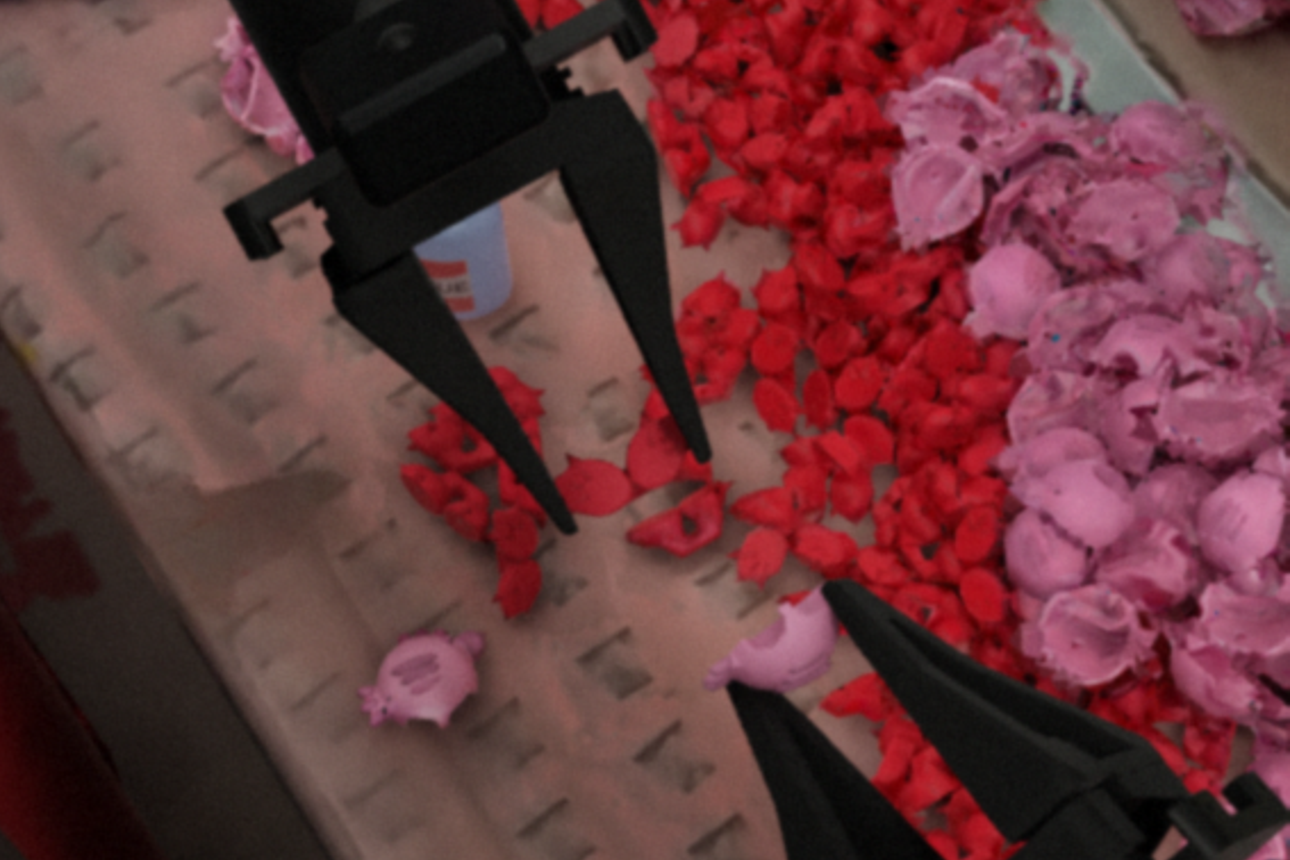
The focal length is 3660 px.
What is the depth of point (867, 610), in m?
0.792
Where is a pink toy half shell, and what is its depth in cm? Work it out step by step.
Location: (786, 670)
Edges: (760, 632), (805, 684)
Span in pixels = √((805 − 760)² + (684 − 632)²) = 69 px
True span ≈ 1.5 cm
Distance from the camera = focal length × true span / span in pixels = 3660 × 1.5 / 69 = 79.6 cm
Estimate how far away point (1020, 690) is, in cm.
79.9
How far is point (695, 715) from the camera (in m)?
1.042
